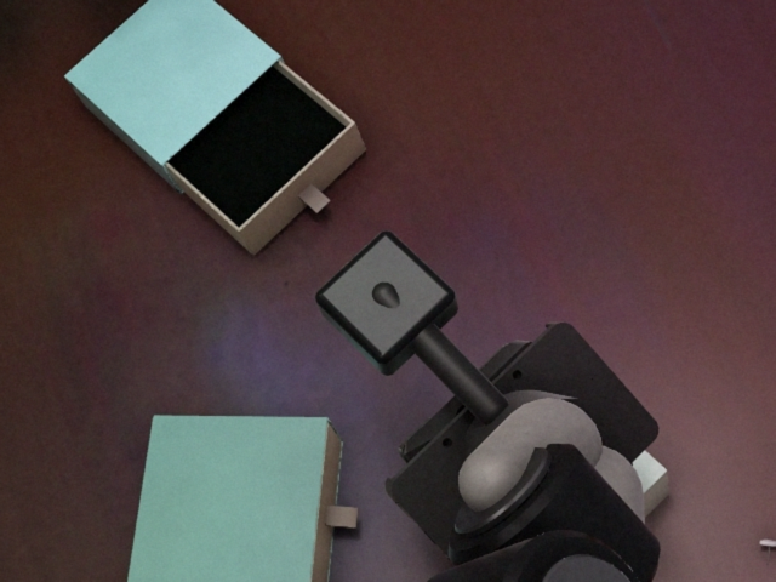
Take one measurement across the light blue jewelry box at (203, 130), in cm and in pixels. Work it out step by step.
Actual size ≈ 9.5 cm
Opposite edges: (162, 177), (275, 51)
Apparent size = sqrt((275 - 162)^2 + (177 - 51)^2) = 169 px
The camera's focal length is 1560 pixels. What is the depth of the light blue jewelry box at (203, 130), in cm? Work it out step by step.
Distance = focal length * actual size / apparent size = 1560 * 9.5 / 169 = 87.7 cm
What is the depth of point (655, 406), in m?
0.785
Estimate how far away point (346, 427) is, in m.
0.815
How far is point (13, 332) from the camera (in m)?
0.880
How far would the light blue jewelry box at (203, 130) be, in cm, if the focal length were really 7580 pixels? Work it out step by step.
Distance = focal length * actual size / apparent size = 7580 * 9.5 / 169 = 426.1 cm
